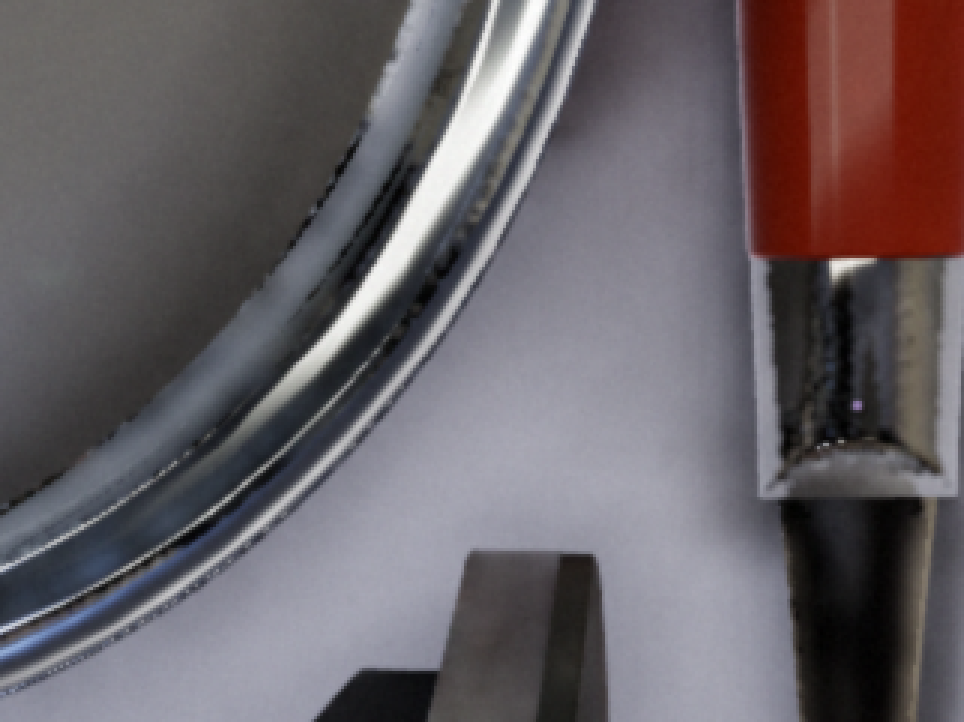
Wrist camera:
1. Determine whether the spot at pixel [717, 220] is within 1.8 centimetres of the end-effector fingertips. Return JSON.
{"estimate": false}
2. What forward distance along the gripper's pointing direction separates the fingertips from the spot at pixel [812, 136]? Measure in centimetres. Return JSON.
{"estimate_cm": 2.3}
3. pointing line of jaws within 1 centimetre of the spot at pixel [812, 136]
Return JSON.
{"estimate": false}
